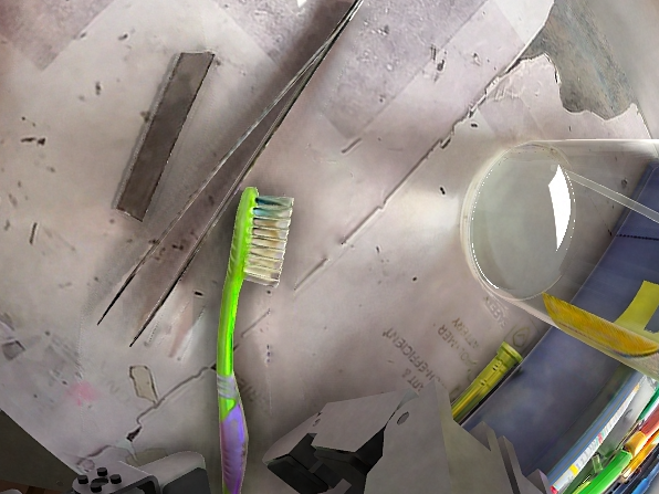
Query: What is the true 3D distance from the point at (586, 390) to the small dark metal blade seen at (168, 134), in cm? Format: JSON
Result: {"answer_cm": 18.0}
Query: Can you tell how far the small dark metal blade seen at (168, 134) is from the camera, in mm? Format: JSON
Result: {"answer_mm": 132}
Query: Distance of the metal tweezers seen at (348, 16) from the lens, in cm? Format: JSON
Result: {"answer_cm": 13.1}
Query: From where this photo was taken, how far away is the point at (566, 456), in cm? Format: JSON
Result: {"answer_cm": 12.7}
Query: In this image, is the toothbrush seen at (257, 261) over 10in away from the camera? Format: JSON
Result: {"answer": false}
